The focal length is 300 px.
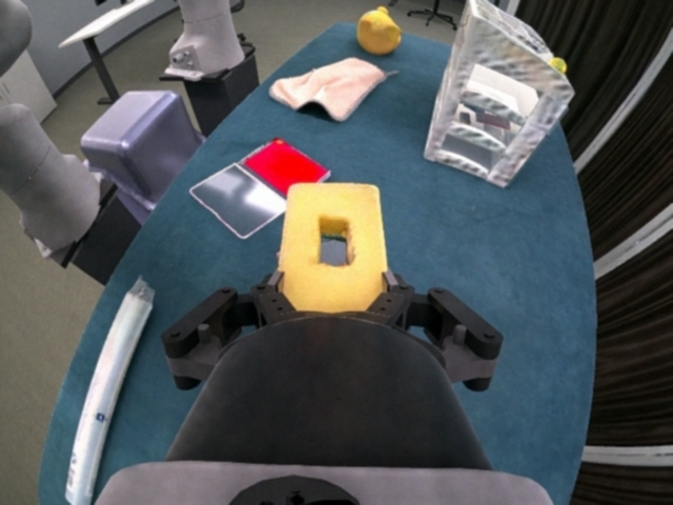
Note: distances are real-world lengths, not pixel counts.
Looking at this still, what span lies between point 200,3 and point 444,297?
0.693 meters

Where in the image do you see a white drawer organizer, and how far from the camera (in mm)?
(516, 89), 295 mm

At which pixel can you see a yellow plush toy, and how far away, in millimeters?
(380, 41), 588 millimeters

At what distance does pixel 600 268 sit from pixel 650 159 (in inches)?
13.43

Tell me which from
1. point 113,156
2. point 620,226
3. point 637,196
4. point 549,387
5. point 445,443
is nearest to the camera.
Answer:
point 445,443

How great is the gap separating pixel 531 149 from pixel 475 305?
24.1 centimetres

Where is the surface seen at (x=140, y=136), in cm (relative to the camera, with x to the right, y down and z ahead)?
(-38.1, -22.6, 45.4)

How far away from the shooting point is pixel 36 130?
9.01 inches

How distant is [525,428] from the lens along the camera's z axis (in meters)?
0.257

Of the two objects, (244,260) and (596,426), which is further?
(596,426)

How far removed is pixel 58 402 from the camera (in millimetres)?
240

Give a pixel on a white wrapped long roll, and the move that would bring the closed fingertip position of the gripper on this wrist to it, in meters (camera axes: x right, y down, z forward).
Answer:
(124, 342), offset (-0.240, 0.083, 0.069)

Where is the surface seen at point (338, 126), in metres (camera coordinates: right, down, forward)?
(0.003, -0.215, 0.474)

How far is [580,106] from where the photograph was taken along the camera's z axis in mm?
671

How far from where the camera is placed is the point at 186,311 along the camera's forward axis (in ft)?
1.045

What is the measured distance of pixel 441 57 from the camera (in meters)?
0.650

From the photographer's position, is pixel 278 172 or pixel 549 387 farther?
pixel 278 172

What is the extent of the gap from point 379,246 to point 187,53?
2.186 ft

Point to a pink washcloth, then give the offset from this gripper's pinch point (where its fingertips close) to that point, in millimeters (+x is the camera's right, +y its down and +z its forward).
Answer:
(344, 85), offset (18, -345, 316)

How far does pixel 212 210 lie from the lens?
1.167 ft

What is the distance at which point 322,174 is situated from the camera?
16.12 inches
